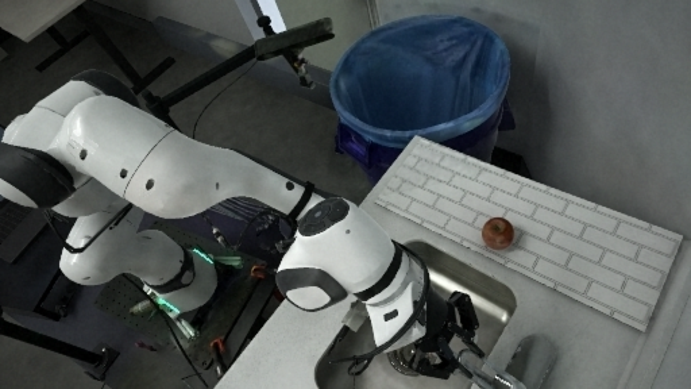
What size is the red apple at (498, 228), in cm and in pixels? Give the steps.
Actual size: about 6.5 cm
Edges: (498, 217), (498, 249)
Size in the image = 249 - 217 = 32 px
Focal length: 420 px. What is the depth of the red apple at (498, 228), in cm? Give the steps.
Distance from the camera = focal length * actual size / size in the image = 420 * 6.5 / 32 = 85.3 cm
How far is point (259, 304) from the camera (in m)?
1.101
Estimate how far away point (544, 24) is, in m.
1.310
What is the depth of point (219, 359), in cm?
100.2
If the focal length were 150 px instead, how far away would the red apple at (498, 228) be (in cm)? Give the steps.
Distance from the camera = focal length * actual size / size in the image = 150 * 6.5 / 32 = 30.5 cm
